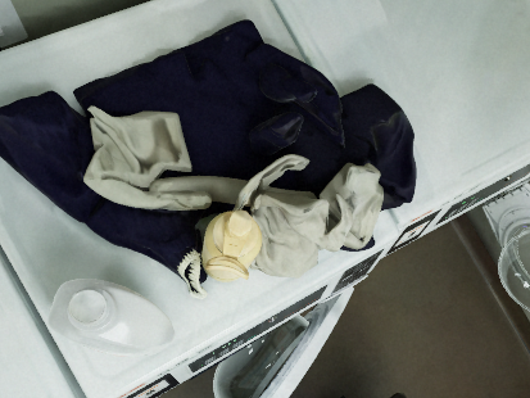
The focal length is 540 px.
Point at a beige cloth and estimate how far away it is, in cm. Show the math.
Pixel: (353, 202)
Edge pixels: (91, 160), (372, 233)
Apparent size = sqrt((372 - 91)**2 + (233 - 160)**2) = 290 px
Actual size ~ 50.7 cm
Depth = focal length * actual size / apparent size = 540 * 50.7 / 290 = 94.4 cm
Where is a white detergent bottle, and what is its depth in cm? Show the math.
Pixel: (146, 322)
Edge pixels: (54, 299), (173, 339)
Apparent size = sqrt((173 - 54)**2 + (339 - 299)**2) = 126 px
Actual size ~ 17.8 cm
Depth = focal length * actual size / apparent size = 540 * 17.8 / 126 = 76.3 cm
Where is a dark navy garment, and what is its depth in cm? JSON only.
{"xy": [229, 105], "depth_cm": 103.3}
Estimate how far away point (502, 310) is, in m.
2.504
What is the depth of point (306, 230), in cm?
94.3
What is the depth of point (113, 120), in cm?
94.6
